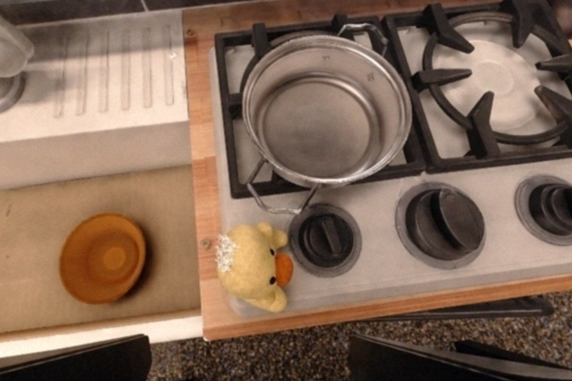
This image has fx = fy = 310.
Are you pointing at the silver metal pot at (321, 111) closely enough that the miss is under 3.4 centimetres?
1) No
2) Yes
1
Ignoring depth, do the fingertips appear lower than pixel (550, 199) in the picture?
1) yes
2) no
1
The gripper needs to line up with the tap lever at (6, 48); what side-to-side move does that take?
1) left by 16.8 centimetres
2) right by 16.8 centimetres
1
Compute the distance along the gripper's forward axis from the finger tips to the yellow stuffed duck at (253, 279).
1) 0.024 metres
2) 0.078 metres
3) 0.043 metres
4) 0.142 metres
3
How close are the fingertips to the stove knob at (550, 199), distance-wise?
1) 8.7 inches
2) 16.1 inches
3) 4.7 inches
1
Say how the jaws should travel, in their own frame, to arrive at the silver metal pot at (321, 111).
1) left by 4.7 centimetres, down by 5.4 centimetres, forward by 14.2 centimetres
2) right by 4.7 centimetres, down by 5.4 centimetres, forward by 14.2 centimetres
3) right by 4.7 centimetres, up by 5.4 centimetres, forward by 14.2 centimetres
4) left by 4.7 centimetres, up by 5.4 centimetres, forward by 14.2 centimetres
3
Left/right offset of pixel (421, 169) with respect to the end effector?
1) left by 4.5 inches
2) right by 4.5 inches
2
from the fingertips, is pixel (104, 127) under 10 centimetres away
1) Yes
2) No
2
